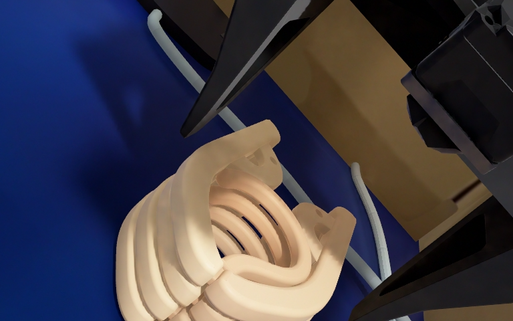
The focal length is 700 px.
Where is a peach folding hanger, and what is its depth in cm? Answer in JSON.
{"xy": [240, 290], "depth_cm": 20.6}
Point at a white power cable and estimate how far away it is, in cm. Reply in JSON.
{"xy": [155, 17], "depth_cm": 38.3}
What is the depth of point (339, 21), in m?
0.466
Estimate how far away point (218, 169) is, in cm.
25.0
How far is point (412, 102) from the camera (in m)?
0.146
